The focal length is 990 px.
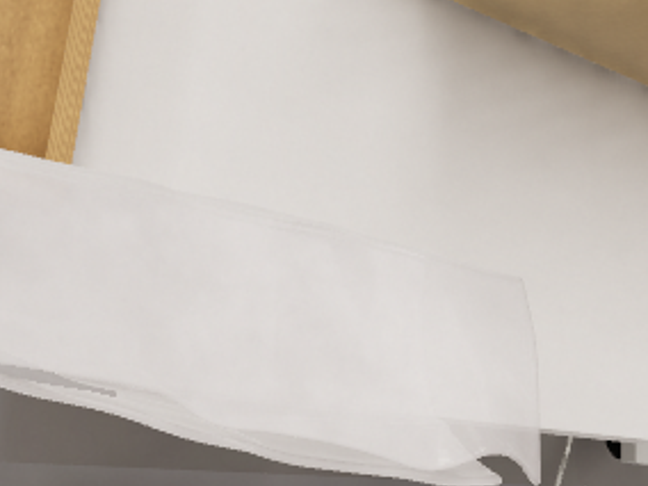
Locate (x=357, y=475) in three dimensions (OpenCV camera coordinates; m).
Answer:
(0.039, 0.275, 1.157)

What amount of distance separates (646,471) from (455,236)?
1.030 metres

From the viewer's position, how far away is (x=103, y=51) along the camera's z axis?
33.8 cm

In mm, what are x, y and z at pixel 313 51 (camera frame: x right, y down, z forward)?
(-4, -70, 363)

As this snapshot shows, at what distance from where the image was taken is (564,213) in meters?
0.384

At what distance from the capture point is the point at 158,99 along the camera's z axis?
1.117 ft

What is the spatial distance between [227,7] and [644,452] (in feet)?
3.232

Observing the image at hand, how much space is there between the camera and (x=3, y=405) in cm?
104.4

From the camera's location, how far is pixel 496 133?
381 mm

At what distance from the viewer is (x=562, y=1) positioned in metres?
0.367

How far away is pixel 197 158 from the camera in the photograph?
34.1 cm

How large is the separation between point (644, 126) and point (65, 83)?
0.756ft

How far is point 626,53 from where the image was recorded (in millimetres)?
388

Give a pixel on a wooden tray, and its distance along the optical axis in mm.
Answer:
(78, 46), 309 mm
